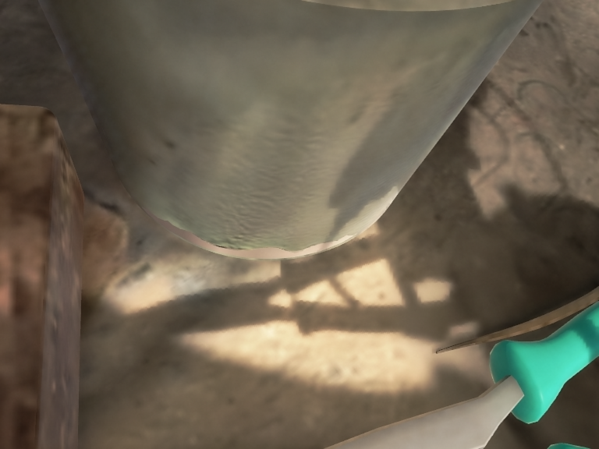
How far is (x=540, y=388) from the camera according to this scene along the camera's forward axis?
0.12 m

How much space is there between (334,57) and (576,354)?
0.10 metres

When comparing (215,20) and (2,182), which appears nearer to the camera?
(215,20)

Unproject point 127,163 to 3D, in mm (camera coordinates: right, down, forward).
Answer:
(-80, -29, 252)

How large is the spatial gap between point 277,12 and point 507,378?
0.347 ft

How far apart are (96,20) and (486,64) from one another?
13.3cm

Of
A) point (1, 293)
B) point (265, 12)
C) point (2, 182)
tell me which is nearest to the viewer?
point (265, 12)

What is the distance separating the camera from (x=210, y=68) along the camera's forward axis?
15.9 centimetres

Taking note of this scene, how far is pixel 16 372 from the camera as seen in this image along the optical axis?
7.37 inches

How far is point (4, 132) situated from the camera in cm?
23.3

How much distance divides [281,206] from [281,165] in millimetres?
35

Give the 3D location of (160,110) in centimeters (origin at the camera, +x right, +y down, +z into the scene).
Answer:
(-4.9, -4.0, 18.8)

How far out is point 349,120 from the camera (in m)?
0.18

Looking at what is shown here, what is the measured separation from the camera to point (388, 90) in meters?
0.17

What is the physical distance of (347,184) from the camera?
0.756ft

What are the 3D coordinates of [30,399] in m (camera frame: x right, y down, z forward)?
(-0.092, 0.060, 0.184)

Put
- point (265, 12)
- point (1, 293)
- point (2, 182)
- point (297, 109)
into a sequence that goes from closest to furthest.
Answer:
point (265, 12)
point (297, 109)
point (1, 293)
point (2, 182)

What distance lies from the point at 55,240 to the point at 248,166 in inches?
3.53

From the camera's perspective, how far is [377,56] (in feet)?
0.50

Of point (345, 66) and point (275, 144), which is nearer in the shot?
point (345, 66)

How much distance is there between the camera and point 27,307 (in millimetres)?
198

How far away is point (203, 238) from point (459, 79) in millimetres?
152
